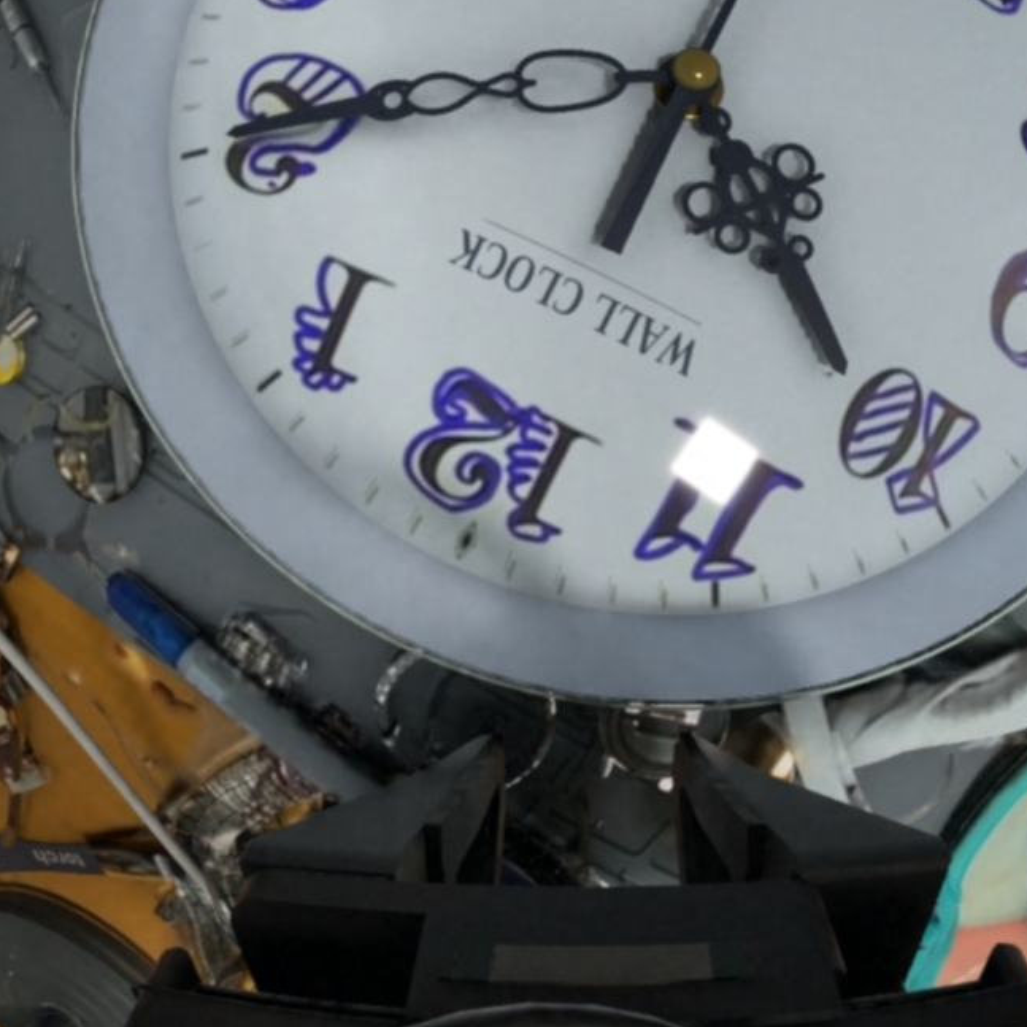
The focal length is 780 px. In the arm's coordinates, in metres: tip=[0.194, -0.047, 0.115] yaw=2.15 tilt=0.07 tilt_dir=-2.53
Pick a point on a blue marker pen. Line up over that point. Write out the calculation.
Blue marker pen: pixel (199, 654)
Where the gripper would land: (588, 712)
Gap right in the picture ≈ -0.091 m
Gap up in the picture ≈ 0.019 m
Picture right, in the arm's axes = (cos(yaw), sin(yaw)) = (cos(2.15), sin(2.15)) = (-0.547, 0.837)
Picture up, in the arm's axes = (-sin(yaw), cos(yaw)) = (-0.837, -0.547)
Move = gap right × picture right + gap up × picture up = -0.091 × (-0.547, 0.837) + 0.019 × (-0.837, -0.547) = (0.034, -0.087) m
Target = tip + move = (0.194, -0.047) + (0.034, -0.087) = (0.228, -0.134) m
Distance to move = √(0.034² + (-0.087)²) = 0.093 m
Already lined up (within 0.02 m)? 0.093 ≥ 0.02, so no
